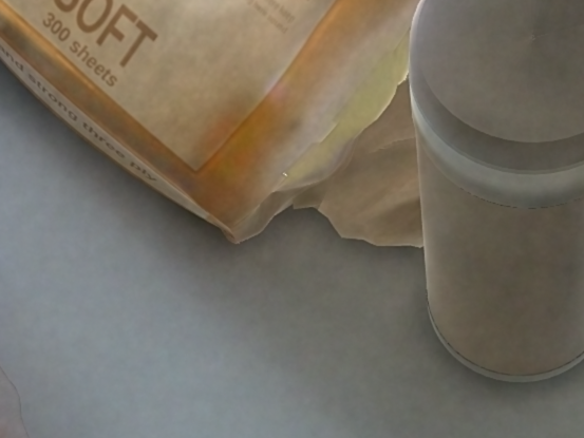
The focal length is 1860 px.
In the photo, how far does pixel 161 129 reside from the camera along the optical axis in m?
0.71

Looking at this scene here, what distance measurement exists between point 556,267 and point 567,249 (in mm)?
13

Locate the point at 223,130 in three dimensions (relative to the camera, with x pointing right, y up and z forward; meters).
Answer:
(-0.026, 0.033, 0.701)

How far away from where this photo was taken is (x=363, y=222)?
2.302 feet

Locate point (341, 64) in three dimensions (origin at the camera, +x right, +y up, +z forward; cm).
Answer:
(1.8, 5.7, 68.5)

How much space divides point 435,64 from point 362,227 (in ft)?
0.63

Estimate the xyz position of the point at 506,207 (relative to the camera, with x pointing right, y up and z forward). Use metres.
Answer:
(0.063, 0.003, 0.542)

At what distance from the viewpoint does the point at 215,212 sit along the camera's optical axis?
0.70 m

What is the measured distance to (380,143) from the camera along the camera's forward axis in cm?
71.4

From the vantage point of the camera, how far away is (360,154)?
715 millimetres

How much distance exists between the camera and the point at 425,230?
620mm

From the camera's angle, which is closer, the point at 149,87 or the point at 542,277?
the point at 542,277

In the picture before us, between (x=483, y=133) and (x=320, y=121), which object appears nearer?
(x=483, y=133)

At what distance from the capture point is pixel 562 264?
0.58 meters

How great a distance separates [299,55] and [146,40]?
0.06m

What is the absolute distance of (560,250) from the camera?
0.57m

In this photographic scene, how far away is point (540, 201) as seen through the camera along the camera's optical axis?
0.53 metres

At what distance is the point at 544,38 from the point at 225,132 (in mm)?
208

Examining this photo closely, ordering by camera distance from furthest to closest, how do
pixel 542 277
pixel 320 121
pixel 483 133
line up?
pixel 320 121
pixel 542 277
pixel 483 133

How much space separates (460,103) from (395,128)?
206 millimetres

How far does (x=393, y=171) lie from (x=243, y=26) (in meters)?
0.08

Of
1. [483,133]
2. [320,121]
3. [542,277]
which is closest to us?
[483,133]

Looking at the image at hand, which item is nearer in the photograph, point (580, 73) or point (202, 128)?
point (580, 73)
